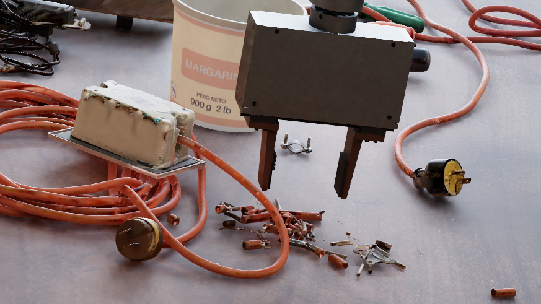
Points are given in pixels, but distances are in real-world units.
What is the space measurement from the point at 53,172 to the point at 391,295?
13.63 inches

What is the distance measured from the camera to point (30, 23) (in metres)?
2.41

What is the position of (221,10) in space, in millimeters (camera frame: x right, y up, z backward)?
(-50, 145, -2356)

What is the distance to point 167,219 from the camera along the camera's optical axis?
2.04 metres

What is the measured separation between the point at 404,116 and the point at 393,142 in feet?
0.29

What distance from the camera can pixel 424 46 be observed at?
8.750 feet

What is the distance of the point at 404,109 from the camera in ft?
8.03

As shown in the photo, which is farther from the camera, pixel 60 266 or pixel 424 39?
pixel 424 39

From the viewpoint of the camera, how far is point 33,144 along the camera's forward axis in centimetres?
216.9

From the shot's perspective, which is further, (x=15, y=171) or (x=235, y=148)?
(x=235, y=148)

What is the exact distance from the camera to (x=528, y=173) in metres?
2.32

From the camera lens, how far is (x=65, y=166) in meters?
2.13

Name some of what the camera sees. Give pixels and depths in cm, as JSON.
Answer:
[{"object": "silver metal clamp", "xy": [308, 149], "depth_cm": 226.1}]

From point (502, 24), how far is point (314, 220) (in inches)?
30.30

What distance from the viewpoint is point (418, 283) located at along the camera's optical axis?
201.2 cm

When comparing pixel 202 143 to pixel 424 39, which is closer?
pixel 202 143

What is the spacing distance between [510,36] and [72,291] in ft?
3.36

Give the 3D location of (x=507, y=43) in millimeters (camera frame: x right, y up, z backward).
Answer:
(277, 127, -2703)
